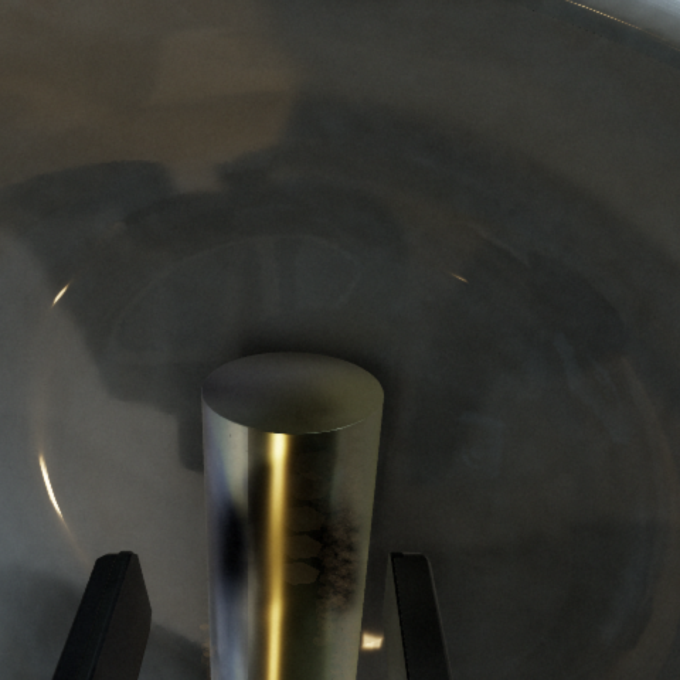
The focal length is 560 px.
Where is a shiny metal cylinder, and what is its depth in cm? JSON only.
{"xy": [276, 585], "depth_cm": 9.1}
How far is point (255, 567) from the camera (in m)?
0.091
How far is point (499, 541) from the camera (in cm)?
11.5
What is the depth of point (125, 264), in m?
0.110
